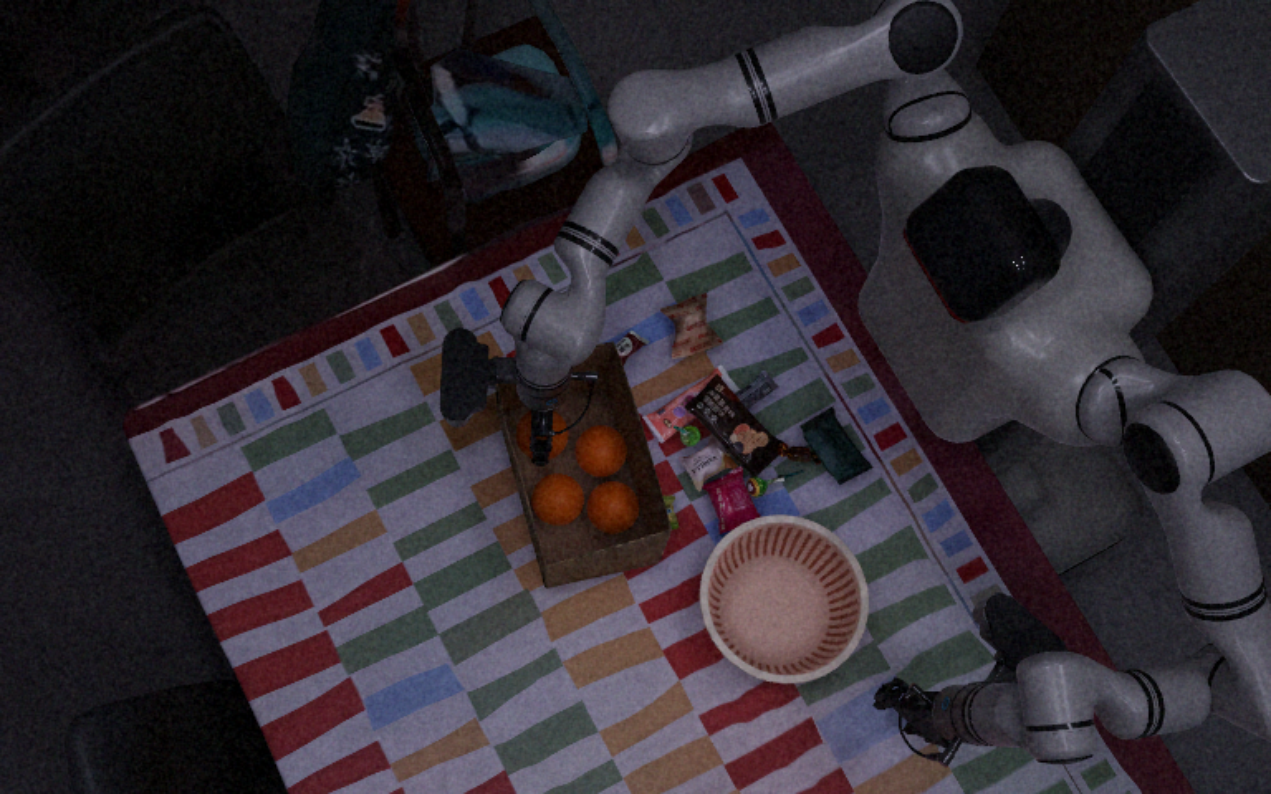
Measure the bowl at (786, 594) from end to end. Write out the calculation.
Actual span ≈ 19.1 cm
Opposite edges: (784, 514), (784, 683)
Span in the image = 683 - 514 = 169 px
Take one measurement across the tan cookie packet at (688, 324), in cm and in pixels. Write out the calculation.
Actual span ≈ 6.5 cm
Opposite edges: (681, 303), (698, 352)
Span in the image = √((698 - 681)² + (352 - 303)²) = 52 px
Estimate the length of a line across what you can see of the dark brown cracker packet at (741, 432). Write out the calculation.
Actual span ≈ 12.1 cm
Opposite edges: (701, 392), (770, 462)
Span in the image = √((770 - 701)² + (462 - 392)²) = 98 px
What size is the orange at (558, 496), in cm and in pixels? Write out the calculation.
Actual span ≈ 6.0 cm
Opposite edges: (546, 522), (569, 476)
Span in the image = √((569 - 546)² + (522 - 476)²) = 51 px
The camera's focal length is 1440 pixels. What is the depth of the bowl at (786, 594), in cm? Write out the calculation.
Depth = focal length × actual span / span in the image = 1440 × 19.1 / 169 = 162.7 cm
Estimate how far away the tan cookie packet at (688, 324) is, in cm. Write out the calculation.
Depth = focal length × actual span / span in the image = 1440 × 6.5 / 52 = 180.0 cm
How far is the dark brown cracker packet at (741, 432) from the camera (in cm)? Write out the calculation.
Depth = focal length × actual span / span in the image = 1440 × 12.1 / 98 = 177.8 cm
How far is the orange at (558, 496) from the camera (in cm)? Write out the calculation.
Depth = focal length × actual span / span in the image = 1440 × 6.0 / 51 = 169.4 cm
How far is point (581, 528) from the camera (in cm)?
171.0
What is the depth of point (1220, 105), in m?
1.19
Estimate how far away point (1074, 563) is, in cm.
221.7
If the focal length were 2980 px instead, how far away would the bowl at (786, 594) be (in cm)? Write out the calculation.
Depth = focal length × actual span / span in the image = 2980 × 19.1 / 169 = 336.8 cm
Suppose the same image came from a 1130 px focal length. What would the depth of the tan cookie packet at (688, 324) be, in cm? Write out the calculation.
Depth = focal length × actual span / span in the image = 1130 × 6.5 / 52 = 141.2 cm
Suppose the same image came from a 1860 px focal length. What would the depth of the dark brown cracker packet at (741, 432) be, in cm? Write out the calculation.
Depth = focal length × actual span / span in the image = 1860 × 12.1 / 98 = 229.7 cm
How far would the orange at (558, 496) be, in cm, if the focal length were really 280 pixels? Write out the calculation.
Depth = focal length × actual span / span in the image = 280 × 6.0 / 51 = 32.9 cm
